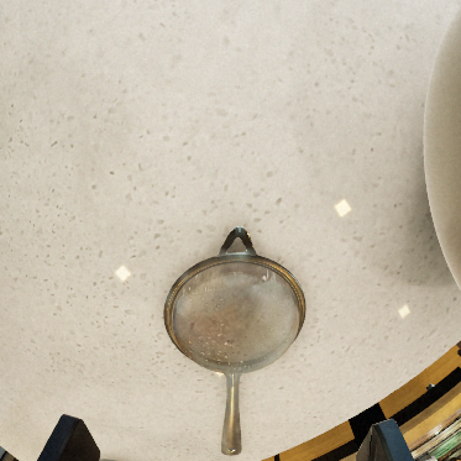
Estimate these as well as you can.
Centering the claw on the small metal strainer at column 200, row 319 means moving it 1.4 cm left and 0.6 cm up.
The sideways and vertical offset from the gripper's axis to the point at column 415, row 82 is 9.8 cm right and 12.6 cm up.
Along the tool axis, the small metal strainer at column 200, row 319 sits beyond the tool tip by 5.3 cm.
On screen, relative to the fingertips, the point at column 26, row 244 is higher.
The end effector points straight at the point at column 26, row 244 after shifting 12.1 cm left and 3.7 cm up.
